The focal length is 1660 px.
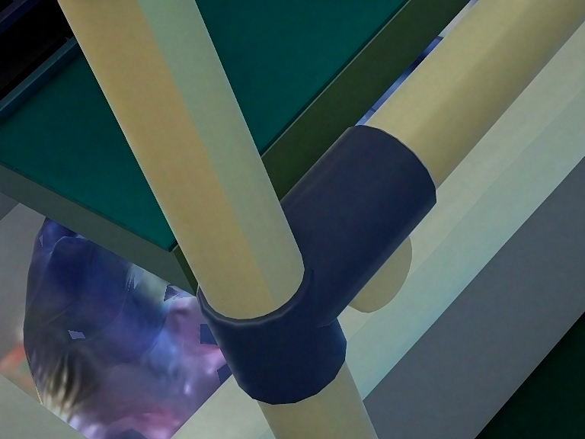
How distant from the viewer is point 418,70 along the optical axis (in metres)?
0.46

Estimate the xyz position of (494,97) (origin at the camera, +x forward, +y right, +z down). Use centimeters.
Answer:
(45.8, 5.6, -3.3)

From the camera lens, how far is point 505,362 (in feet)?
3.01

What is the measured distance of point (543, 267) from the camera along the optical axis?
90.8cm

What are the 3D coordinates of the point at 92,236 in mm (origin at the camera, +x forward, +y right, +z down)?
(463, -56, 5)

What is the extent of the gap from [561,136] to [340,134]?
0.39m

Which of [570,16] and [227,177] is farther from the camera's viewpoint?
[570,16]

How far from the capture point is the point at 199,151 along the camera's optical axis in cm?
37.5

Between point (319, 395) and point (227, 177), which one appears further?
point (319, 395)

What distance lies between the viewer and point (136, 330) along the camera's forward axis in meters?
0.85

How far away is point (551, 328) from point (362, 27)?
1.673ft

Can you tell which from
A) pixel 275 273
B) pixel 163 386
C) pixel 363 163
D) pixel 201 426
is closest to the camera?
pixel 275 273

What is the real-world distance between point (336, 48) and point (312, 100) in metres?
0.02

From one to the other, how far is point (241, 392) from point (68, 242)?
18.6 cm

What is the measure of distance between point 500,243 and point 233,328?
44.9cm

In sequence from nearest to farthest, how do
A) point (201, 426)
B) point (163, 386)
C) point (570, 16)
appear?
1. point (570, 16)
2. point (201, 426)
3. point (163, 386)

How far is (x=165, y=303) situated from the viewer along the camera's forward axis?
33.22 inches

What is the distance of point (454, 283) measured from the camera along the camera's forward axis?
819 millimetres

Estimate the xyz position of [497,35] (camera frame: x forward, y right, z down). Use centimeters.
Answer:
(46.1, 5.7, -5.1)

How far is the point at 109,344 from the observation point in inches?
33.72

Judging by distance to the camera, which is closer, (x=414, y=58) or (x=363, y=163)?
(x=363, y=163)

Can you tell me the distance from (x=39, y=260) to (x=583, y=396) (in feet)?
1.02

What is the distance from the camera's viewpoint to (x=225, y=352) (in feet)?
1.43
